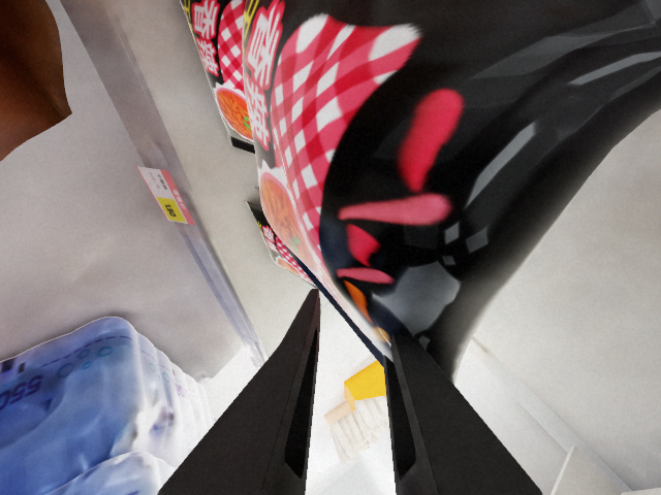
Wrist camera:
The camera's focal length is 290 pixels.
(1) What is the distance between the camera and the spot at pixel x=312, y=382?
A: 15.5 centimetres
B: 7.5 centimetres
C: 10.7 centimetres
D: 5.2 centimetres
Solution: C
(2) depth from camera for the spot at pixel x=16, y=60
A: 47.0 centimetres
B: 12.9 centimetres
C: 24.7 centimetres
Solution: B
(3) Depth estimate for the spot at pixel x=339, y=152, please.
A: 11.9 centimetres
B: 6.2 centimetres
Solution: B
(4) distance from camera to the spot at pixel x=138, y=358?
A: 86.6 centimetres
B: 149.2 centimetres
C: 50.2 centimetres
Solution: C
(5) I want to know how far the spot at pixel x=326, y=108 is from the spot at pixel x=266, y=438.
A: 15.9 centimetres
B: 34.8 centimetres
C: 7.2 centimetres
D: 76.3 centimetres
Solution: C
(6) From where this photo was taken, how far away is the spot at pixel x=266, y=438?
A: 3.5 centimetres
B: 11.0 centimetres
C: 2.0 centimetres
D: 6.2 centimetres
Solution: D
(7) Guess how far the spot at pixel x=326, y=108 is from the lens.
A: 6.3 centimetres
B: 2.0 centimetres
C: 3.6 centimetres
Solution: A
